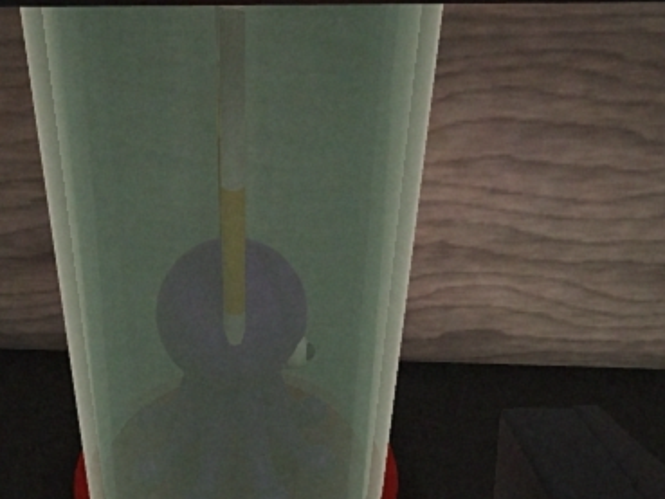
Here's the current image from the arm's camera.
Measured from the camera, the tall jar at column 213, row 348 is 5 inches away.
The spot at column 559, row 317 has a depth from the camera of 8 inches.
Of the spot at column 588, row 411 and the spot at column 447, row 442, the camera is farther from the spot at column 447, row 442.
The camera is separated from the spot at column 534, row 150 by 7 inches.
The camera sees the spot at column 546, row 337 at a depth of 8 inches.
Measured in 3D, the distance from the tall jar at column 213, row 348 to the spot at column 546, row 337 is 4 inches.
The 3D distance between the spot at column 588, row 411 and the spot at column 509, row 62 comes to 3 inches.
